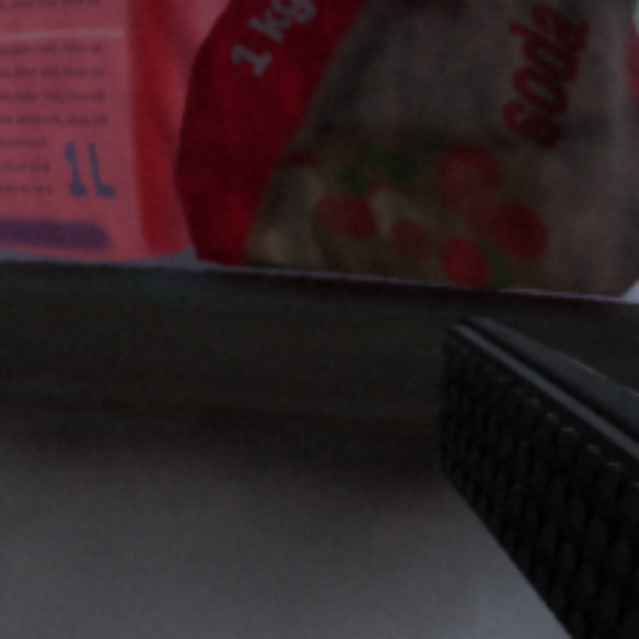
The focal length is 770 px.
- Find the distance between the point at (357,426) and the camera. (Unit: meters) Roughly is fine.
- 0.28 meters
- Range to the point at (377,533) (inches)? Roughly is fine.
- 9 inches
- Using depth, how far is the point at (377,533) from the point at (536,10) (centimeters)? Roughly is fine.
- 17 centimeters
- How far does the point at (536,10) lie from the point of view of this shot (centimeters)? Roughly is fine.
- 22 centimeters
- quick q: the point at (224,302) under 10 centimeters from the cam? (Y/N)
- N
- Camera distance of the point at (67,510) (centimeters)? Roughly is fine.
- 23 centimeters
